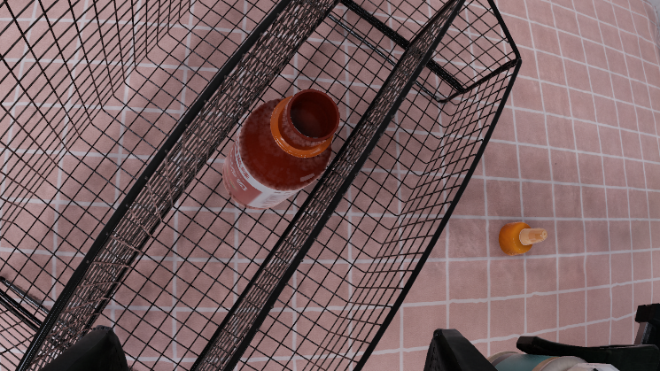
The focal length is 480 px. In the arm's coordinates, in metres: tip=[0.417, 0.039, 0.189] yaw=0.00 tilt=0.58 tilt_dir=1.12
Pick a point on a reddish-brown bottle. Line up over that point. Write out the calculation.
Reddish-brown bottle: pixel (304, 132)
Where the gripper would land: (199, 297)
Gap right in the picture ≈ 0.037 m
Gap up in the picture ≈ 0.085 m
Picture right, in the arm's axes = (cos(yaw), sin(yaw)) = (cos(0.00), sin(0.00)) = (1.000, 0.000)
Picture up, in the arm's axes = (-sin(yaw), cos(yaw)) = (0.000, 1.000)
Move = gap right · picture right + gap up · picture up = 0.037 · (1.000, 0.000) + 0.085 · (0.000, 1.000) = (0.037, 0.085) m
Goal = tip + move = (0.417, 0.039) + (0.037, 0.085) = (0.454, 0.124) m
Length of the move = √(0.037² + 0.085²) = 0.093 m
Already lined up (within 0.02 m)? 0.093 ≥ 0.02, so no
